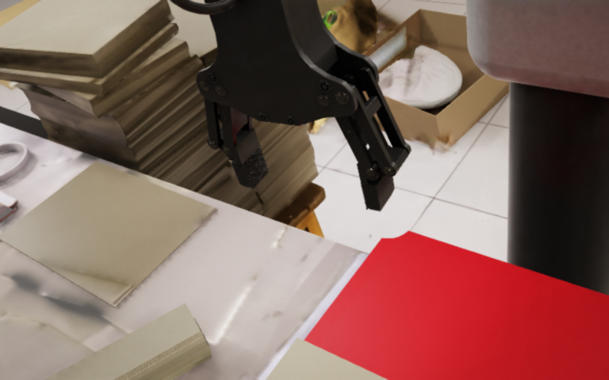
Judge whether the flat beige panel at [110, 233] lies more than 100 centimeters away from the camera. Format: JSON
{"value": false}
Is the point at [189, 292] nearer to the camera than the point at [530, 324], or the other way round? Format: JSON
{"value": "point at [530, 324]"}
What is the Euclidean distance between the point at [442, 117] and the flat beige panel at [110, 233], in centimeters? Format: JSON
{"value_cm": 139.3}
